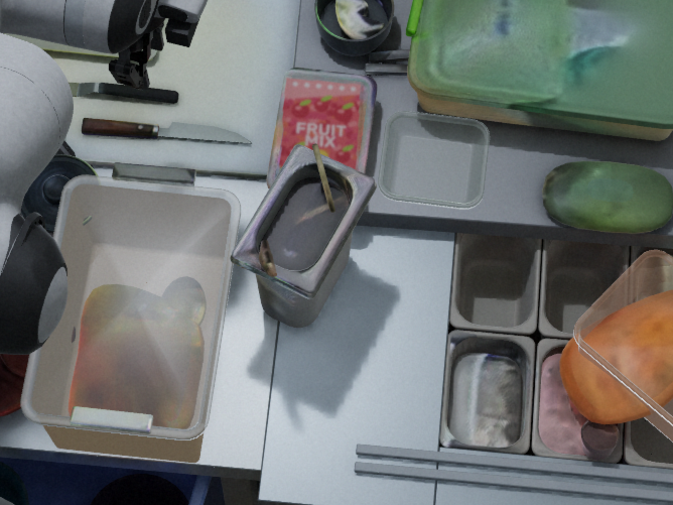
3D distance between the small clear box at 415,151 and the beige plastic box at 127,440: 1.7 ft
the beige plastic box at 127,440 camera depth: 6.8 ft
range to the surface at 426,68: 7.3 ft
